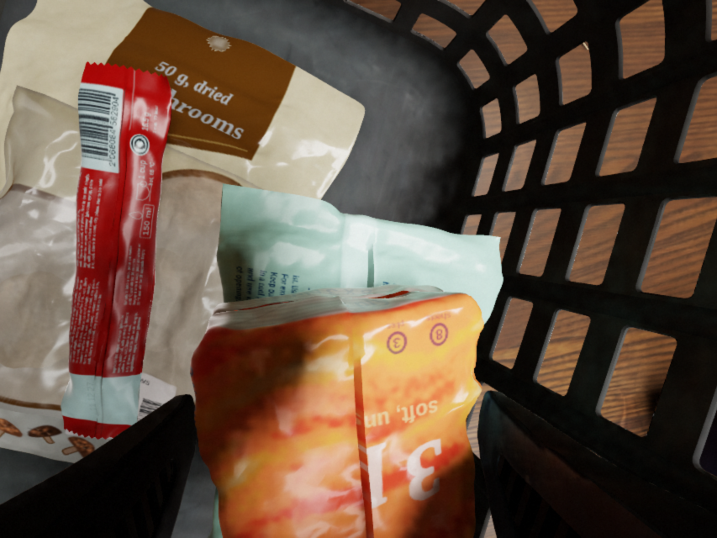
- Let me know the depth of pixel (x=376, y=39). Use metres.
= 0.185
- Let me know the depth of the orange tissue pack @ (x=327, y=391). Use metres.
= 0.064
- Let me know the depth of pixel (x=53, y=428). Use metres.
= 0.150
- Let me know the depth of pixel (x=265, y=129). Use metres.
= 0.149
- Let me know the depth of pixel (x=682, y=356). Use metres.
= 0.090
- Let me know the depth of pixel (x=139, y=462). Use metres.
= 0.062
